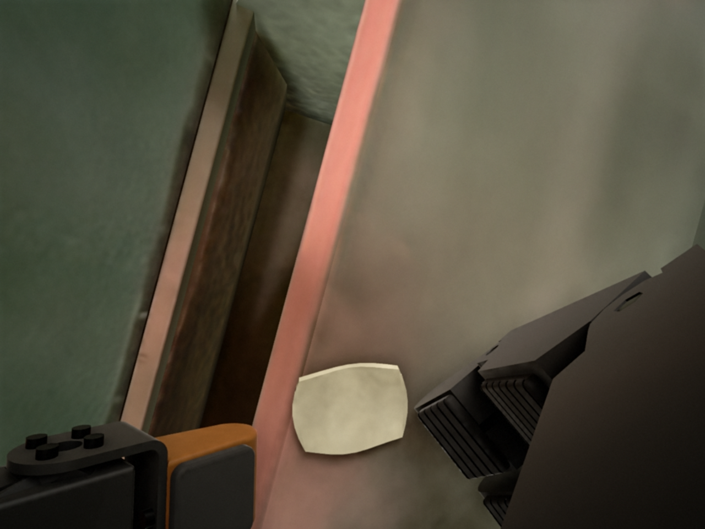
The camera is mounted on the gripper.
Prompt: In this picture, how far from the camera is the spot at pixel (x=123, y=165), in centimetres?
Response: Around 33.7 centimetres

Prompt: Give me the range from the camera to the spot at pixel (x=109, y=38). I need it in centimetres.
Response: Around 30.1 centimetres

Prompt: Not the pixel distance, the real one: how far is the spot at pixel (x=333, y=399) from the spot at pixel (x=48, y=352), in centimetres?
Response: Around 29.3 centimetres

